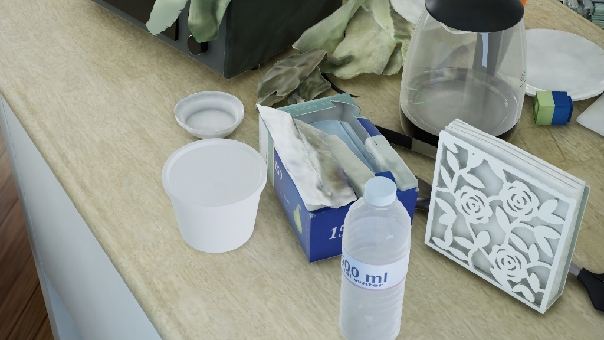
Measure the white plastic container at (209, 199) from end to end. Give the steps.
Real span ≈ 12.7 cm
Edge pixels: (201, 140), (240, 245)
Apparent span = √((240 - 201)² + (245 - 140)²) = 112 px
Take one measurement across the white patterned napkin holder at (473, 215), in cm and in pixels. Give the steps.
Real span ≈ 15.8 cm
Edge pixels: (430, 198), (573, 252)
Apparent span = √((573 - 430)² + (252 - 198)²) = 153 px
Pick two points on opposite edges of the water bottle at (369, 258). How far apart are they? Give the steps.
Real span ≈ 6.3 cm
Edge pixels: (341, 257), (408, 260)
Apparent span = √((408 - 341)² + (260 - 257)²) = 67 px
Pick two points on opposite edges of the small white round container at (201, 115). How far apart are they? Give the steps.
Real span ≈ 8.8 cm
Edge pixels: (175, 117), (244, 112)
Apparent span = √((244 - 175)² + (117 - 112)²) = 69 px
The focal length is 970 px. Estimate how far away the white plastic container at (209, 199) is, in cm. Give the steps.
Distance = focal length · real span / apparent span = 970 · 12.7 / 112 = 110.0 cm
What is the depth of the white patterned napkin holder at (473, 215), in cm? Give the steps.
Distance = focal length · real span / apparent span = 970 · 15.8 / 153 = 100.2 cm
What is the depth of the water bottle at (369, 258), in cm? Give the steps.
Distance = focal length · real span / apparent span = 970 · 6.3 / 67 = 91.2 cm
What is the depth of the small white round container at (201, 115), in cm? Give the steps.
Distance = focal length · real span / apparent span = 970 · 8.8 / 69 = 123.7 cm
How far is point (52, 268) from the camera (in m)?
1.661
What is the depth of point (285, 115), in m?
1.066
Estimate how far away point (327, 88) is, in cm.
131.6
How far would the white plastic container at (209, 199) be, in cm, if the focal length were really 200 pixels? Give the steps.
Distance = focal length · real span / apparent span = 200 · 12.7 / 112 = 22.7 cm
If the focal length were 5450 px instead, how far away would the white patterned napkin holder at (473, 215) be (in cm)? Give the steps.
Distance = focal length · real span / apparent span = 5450 · 15.8 / 153 = 562.8 cm
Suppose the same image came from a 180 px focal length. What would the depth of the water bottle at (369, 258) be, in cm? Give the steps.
Distance = focal length · real span / apparent span = 180 · 6.3 / 67 = 16.9 cm
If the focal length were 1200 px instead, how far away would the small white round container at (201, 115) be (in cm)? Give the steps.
Distance = focal length · real span / apparent span = 1200 · 8.8 / 69 = 153.0 cm
